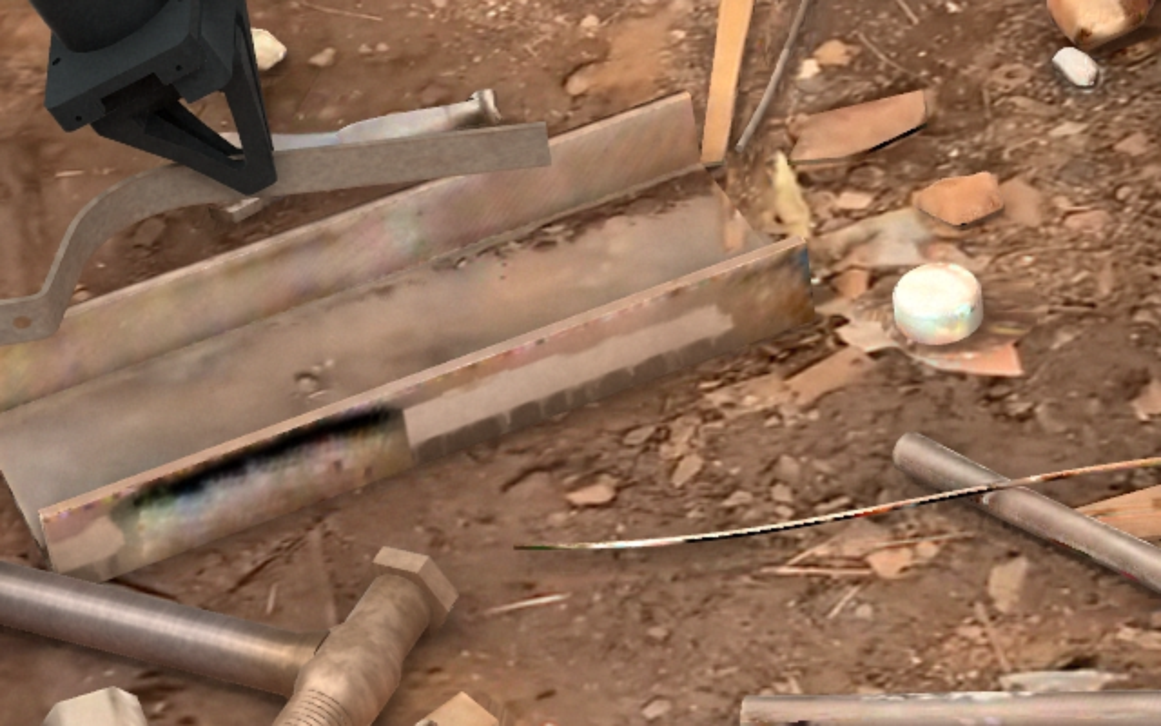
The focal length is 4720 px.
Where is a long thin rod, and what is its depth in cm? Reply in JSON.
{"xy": [955, 494], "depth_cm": 176.7}
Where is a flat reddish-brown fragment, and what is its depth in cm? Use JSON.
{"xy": [853, 127], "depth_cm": 197.7}
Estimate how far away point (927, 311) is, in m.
1.86
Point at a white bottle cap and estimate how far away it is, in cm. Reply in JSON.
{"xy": [933, 307], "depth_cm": 186.0}
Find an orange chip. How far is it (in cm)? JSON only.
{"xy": [980, 191], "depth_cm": 192.3}
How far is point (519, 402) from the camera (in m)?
1.85
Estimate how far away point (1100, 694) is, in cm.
167.1
